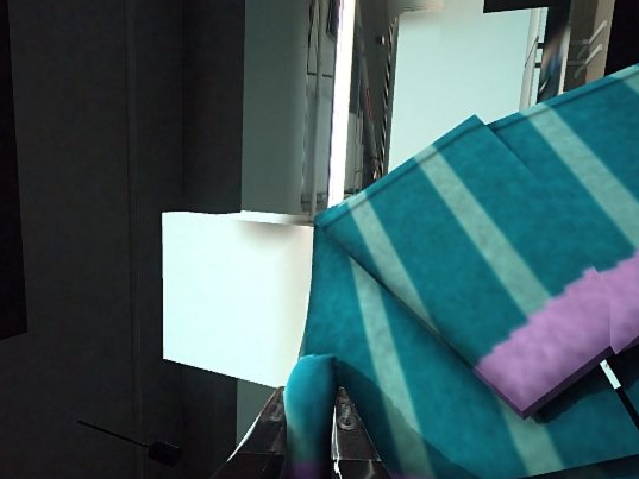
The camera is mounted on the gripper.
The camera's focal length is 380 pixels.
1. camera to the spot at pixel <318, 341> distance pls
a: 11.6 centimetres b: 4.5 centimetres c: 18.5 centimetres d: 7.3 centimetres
a
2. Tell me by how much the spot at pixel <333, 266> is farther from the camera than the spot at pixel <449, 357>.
3.1 centimetres
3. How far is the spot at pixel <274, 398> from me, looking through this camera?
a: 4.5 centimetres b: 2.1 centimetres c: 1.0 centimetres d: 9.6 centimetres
d
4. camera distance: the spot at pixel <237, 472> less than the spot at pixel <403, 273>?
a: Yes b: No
a
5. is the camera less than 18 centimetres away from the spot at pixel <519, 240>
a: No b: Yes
b
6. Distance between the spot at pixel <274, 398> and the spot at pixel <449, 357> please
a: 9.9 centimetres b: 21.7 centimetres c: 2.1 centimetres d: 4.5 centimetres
d
